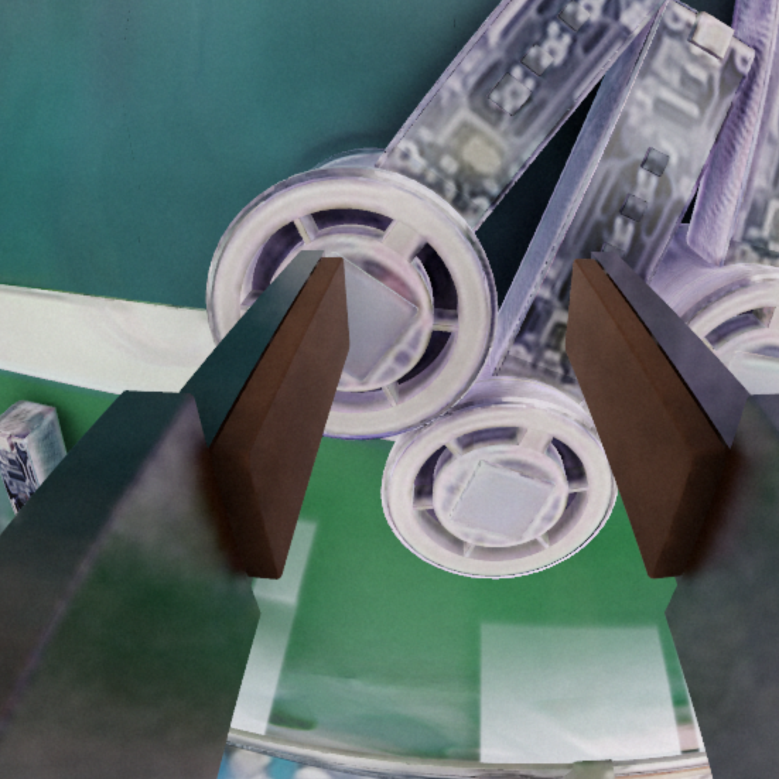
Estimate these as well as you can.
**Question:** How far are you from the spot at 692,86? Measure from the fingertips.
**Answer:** Around 74 mm, I'd say.

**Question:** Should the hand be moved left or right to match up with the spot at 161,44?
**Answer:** That's left.

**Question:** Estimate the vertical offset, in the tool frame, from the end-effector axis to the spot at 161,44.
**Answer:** A correction of 48 mm up.

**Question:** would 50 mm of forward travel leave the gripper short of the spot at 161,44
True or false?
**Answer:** True

